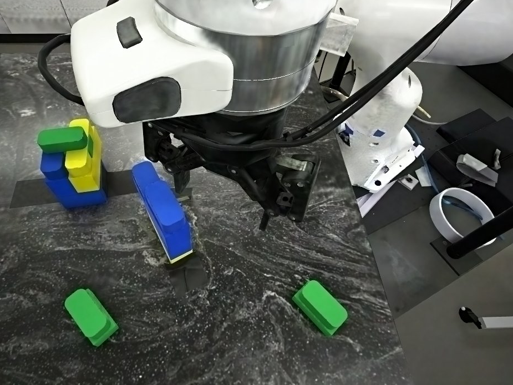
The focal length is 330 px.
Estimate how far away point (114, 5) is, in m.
0.171
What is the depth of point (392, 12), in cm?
41.5
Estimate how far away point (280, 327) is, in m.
0.427
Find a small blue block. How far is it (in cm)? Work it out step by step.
Location: (54, 179)
Edge pixels: (49, 153), (63, 195)
Apparent span = √((63 − 49)² + (195 − 153)²) = 44 px
True span ≈ 6.6 cm
Depth = focal length × true span / apparent span = 330 × 6.6 / 44 = 49.5 cm
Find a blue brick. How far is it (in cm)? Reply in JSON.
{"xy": [74, 202], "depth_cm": 50.3}
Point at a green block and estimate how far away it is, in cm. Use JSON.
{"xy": [317, 310], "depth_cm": 40.4}
